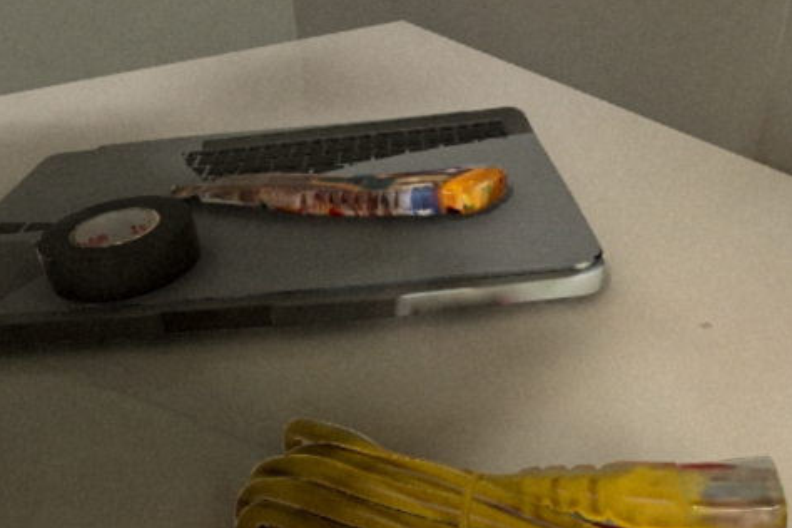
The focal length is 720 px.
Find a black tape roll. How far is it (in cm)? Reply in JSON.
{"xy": [99, 259], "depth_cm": 28.5}
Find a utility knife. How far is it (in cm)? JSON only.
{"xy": [406, 196], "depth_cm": 31.4}
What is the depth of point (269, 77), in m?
0.63
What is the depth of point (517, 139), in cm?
39.3
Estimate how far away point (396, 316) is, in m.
0.28
